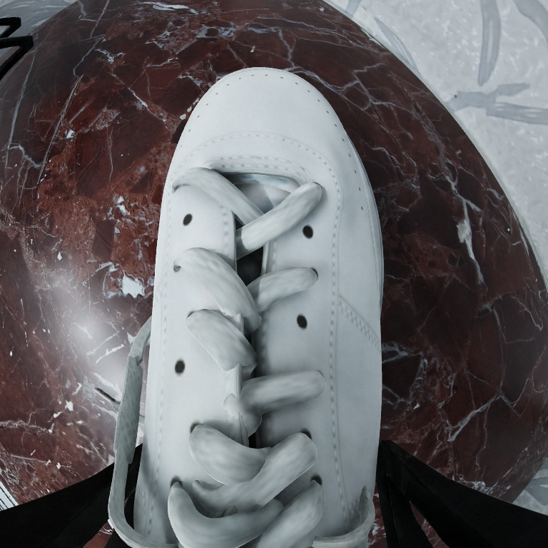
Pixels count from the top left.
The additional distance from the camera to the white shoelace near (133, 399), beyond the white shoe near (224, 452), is 3 centimetres.
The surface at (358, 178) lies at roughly 10 centimetres from the camera.
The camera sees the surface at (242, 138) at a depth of 8 centimetres.
